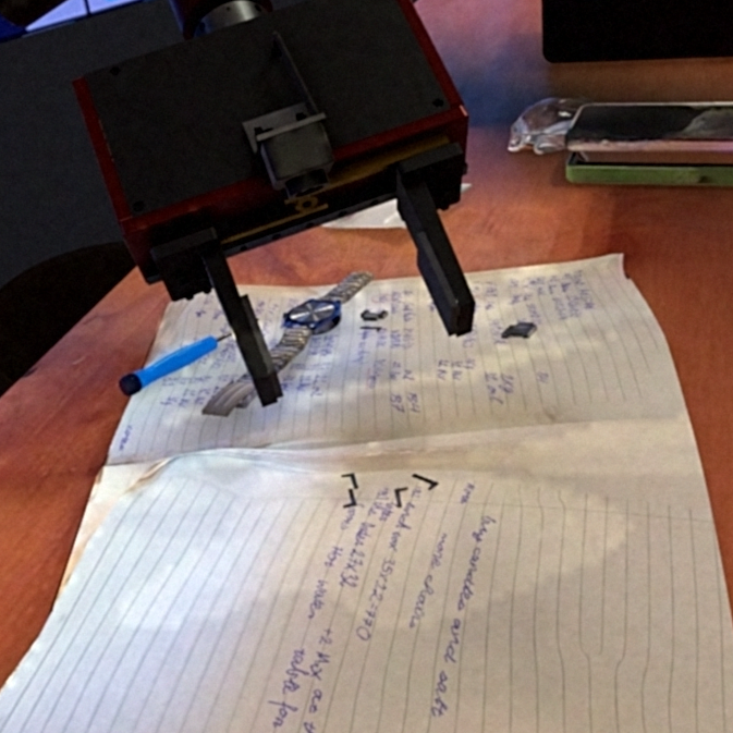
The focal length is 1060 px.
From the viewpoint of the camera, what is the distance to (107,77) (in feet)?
1.472

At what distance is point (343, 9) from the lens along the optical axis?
1.502 ft

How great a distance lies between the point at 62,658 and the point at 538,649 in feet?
0.502

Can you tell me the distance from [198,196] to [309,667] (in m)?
0.195

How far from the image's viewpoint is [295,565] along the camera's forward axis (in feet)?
1.195

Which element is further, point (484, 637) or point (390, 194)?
point (390, 194)

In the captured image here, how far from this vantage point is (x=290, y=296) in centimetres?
59.1

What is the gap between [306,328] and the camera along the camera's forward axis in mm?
540

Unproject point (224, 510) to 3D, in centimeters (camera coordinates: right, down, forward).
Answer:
(-5.4, 5.4, 39.8)

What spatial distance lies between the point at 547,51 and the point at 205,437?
2.130 ft

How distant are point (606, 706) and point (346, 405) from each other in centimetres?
19.7

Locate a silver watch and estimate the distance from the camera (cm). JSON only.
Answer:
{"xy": [313, 324], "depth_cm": 54.3}

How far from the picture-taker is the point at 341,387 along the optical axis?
47.8 cm

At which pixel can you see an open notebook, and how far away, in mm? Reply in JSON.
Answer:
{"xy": [517, 732], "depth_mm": 298}

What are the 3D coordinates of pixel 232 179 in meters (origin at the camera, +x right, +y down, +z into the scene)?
(-0.054, -0.076, 0.426)

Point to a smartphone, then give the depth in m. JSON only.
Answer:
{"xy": [681, 136], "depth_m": 0.685}

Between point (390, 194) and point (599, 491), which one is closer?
point (599, 491)

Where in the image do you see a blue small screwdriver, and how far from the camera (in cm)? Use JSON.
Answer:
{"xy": [183, 358], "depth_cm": 52.3}

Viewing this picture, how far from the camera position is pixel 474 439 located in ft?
1.425

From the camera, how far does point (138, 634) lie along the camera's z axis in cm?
34.4

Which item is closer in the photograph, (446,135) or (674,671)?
(674,671)
